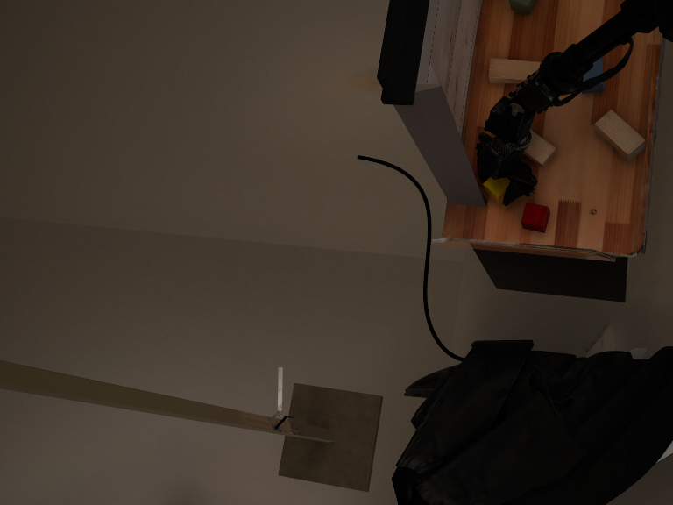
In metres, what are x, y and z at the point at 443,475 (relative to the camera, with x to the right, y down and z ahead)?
(0.135, 0.281, 1.127)

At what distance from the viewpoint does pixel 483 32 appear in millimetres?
1263

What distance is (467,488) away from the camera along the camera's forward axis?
111.2cm

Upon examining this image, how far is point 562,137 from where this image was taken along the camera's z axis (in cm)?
119.2

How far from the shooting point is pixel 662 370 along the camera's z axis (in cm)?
109.1

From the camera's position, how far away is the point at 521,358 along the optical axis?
112.2cm

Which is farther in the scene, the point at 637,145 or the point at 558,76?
the point at 637,145

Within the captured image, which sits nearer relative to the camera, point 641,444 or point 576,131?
point 641,444

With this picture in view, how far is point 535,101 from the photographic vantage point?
97.5cm

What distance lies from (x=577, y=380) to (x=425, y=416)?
7.76 inches

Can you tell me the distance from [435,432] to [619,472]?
0.226 m

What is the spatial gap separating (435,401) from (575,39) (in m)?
0.528

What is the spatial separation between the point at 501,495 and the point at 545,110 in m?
0.468

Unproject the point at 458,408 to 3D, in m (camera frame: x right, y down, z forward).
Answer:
(0.155, 0.198, 1.131)

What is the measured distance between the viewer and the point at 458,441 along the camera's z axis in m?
1.129

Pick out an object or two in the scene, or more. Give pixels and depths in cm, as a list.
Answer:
- wooden arch (617, 128): 114.3 cm
- red block (536, 216): 114.5 cm

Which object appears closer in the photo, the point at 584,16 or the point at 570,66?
the point at 570,66

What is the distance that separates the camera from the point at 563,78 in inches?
37.50
